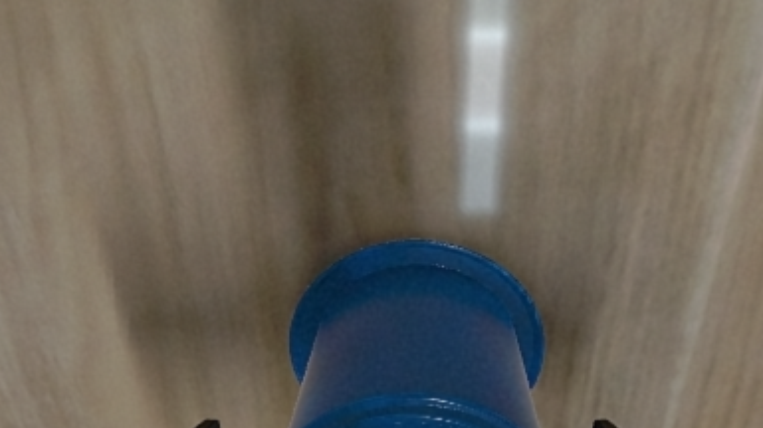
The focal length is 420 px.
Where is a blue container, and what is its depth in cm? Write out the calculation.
Position in the image: (397, 359)
Opposite edges: (291, 418), (537, 418)
Apparent size = 537 − 291 = 246 px
True size ≈ 5.2 cm
Depth = focal length × true size / apparent size = 420 × 5.2 / 246 = 8.9 cm
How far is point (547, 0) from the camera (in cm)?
9.8
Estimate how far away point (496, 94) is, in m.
0.10
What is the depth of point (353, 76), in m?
0.10
